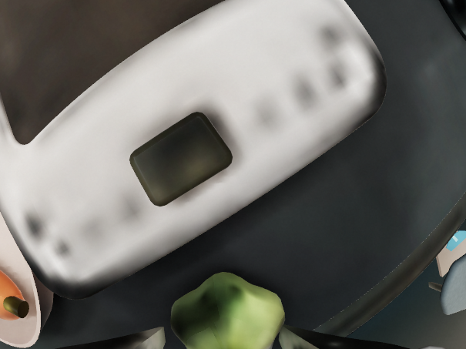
point (28, 287) lateral side vs the fingertips - Left.
distance, fingertips to point (25, 291) - 13.4 cm.
fingers to point (28, 287) forward along the approach axis - 1.6 cm.
